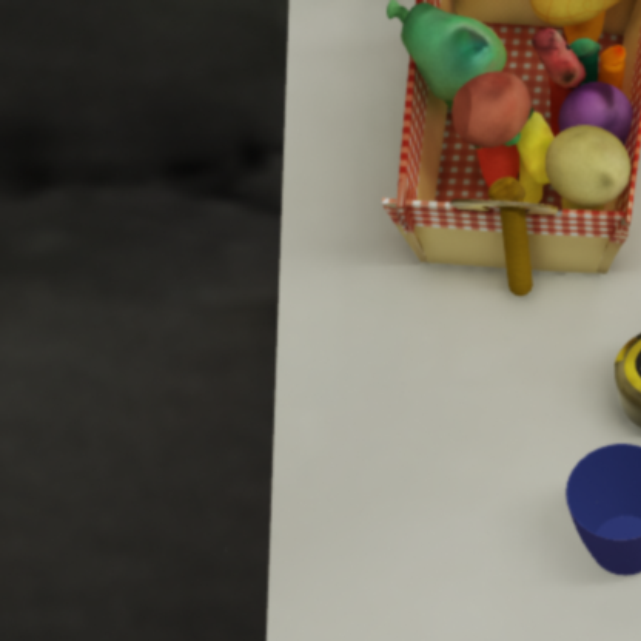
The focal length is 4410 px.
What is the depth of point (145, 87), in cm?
430.5
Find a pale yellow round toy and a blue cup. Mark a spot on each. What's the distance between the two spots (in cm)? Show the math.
Pale yellow round toy: at (594, 164), depth ≈ 316.1 cm
Blue cup: at (627, 541), depth ≈ 306.1 cm
Difference across the image ≈ 26.7 cm
Depth difference = 316.1 − 306.1 = 10.0 cm
Total distance = √(difference across the image² + depth difference²) = √(26.7² + 10.0²) = 28.5 cm
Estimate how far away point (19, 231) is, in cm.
422.4
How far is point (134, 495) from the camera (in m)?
4.069
